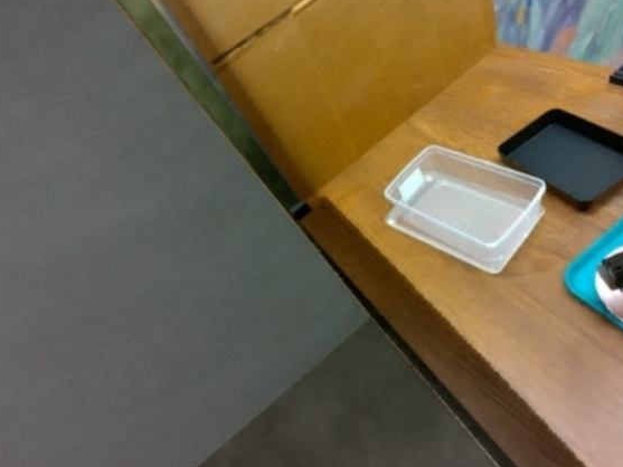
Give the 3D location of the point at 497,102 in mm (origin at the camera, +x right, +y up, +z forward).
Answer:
(537, 378, 1094)

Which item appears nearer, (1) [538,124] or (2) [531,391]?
(2) [531,391]

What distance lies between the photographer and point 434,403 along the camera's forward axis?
138.8 centimetres

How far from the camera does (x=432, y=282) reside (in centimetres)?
84.8

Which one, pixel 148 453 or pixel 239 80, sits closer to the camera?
pixel 239 80

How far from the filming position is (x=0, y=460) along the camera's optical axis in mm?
1236

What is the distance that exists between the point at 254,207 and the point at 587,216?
0.845m

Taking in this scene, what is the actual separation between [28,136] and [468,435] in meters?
1.473

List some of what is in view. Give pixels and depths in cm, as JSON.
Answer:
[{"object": "black bin", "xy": [581, 154], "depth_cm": 85.5}, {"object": "clear plastic bin", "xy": [417, 201], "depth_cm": 100.0}]

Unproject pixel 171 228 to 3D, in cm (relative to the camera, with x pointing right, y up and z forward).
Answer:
(-36.9, 1.1, 109.7)

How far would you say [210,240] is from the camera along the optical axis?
46.04 inches

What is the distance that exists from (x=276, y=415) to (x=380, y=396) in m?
0.471

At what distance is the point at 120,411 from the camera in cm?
134.8

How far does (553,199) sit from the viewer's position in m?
0.825

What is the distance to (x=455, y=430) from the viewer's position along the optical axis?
1302mm

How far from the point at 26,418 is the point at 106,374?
0.744 feet

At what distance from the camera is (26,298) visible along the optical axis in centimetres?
102.6

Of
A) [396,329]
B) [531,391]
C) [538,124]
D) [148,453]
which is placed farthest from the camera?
[148,453]
